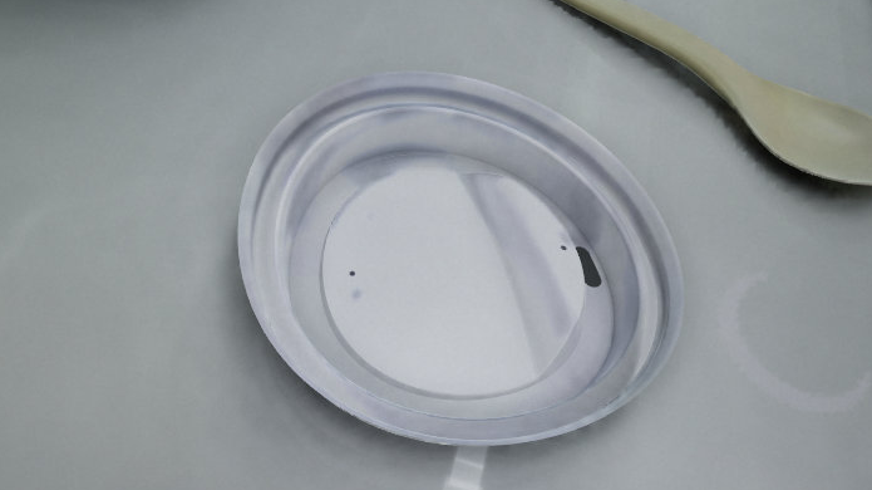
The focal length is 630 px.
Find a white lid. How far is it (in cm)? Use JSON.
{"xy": [466, 221], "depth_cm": 15.7}
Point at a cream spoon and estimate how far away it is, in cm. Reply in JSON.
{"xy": [796, 114], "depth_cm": 19.5}
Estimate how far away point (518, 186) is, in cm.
15.7
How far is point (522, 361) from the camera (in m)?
0.139
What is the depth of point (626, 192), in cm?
15.3
